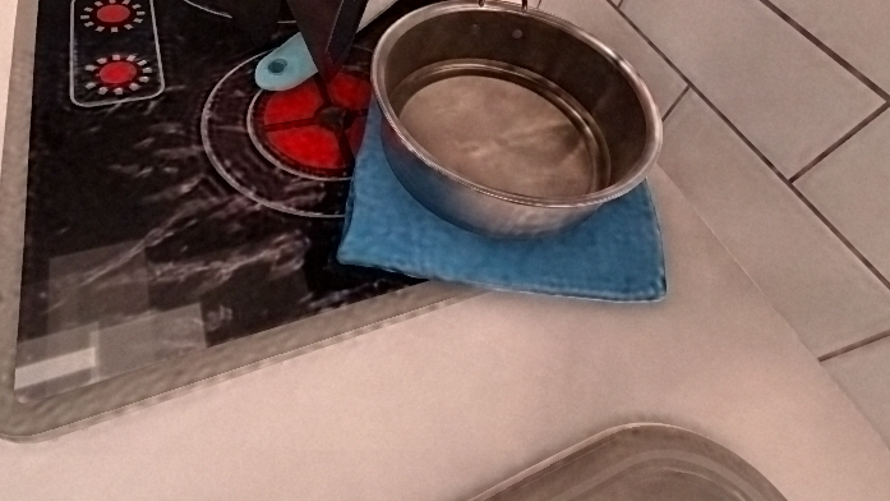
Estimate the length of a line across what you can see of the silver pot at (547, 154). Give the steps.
Real span: about 9.5 cm
Opposite edges: (422, 7), (590, 217)
Span in the image = sqrt((590 - 422)^2 + (217 - 7)^2) = 269 px
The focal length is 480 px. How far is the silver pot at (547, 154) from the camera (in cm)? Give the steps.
Distance from the camera = focal length * real span / span in the image = 480 * 9.5 / 269 = 17.0 cm
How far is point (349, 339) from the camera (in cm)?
13.9
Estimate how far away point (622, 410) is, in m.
0.141
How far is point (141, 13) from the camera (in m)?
0.199
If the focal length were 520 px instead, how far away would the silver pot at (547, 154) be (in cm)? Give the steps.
Distance from the camera = focal length * real span / span in the image = 520 * 9.5 / 269 = 18.4 cm
